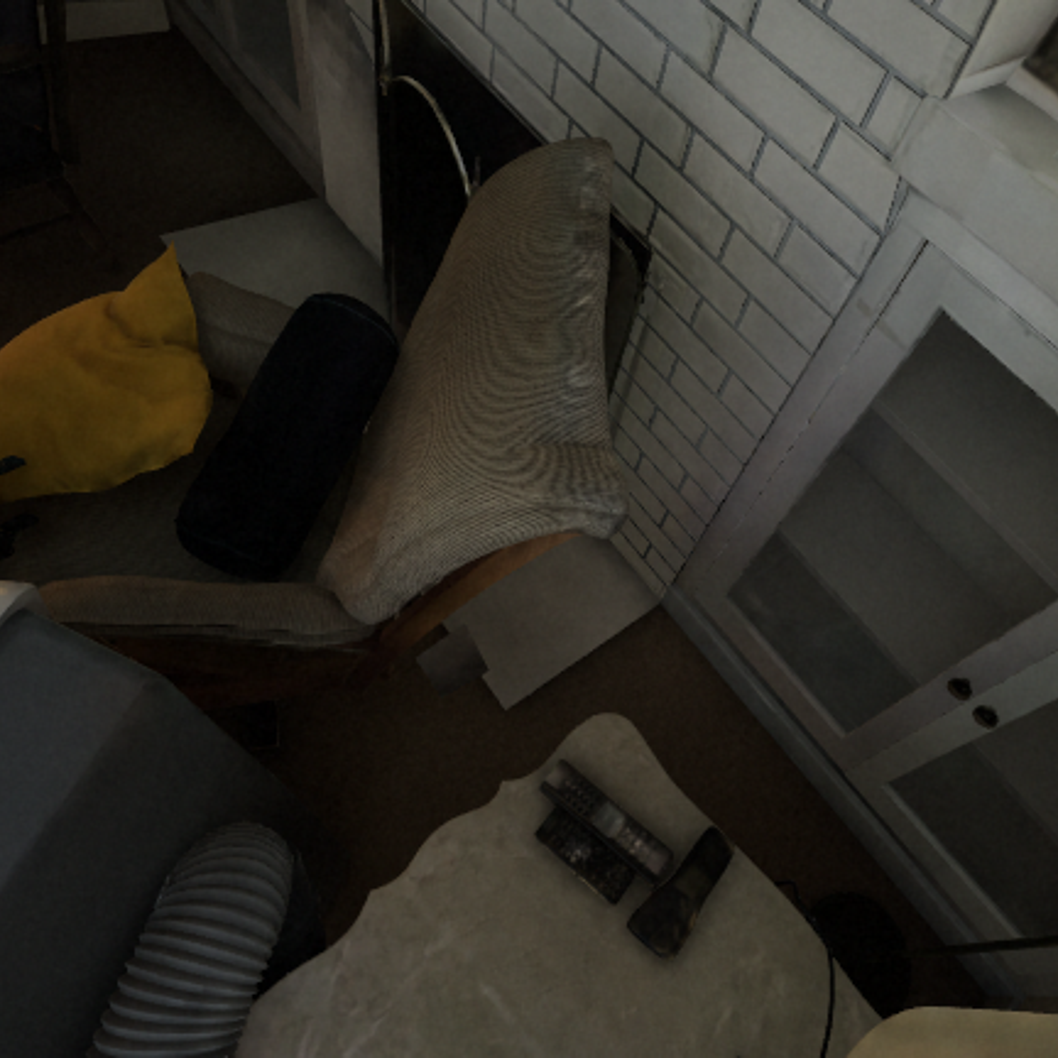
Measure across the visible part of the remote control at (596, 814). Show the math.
Physical size ≈ 18.5 cm
Edge pixels: (548, 773), (663, 871)
Apparent size = √((663 − 548)² + (871 − 773)²) = 151 px
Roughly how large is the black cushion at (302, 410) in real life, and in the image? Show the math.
Physical size ≈ 43.9 cm
Edge pixels: (218, 568), (362, 301)
Apparent size = √((362 − 218)² + (568 − 301)²) = 303 px
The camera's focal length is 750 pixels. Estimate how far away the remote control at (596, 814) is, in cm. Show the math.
Distance from the camera = focal length × physical size ÷ apparent size = 750 × 18.5 ÷ 151 = 91.9 cm
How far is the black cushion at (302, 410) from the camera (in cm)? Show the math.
Distance from the camera = focal length × physical size ÷ apparent size = 750 × 43.9 ÷ 303 = 108.7 cm
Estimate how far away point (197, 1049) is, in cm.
70.3
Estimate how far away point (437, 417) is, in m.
0.78
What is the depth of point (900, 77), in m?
0.85
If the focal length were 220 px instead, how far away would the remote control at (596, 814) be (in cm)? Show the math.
Distance from the camera = focal length × physical size ÷ apparent size = 220 × 18.5 ÷ 151 = 27.0 cm
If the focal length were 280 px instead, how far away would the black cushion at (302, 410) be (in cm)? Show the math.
Distance from the camera = focal length × physical size ÷ apparent size = 280 × 43.9 ÷ 303 = 40.6 cm
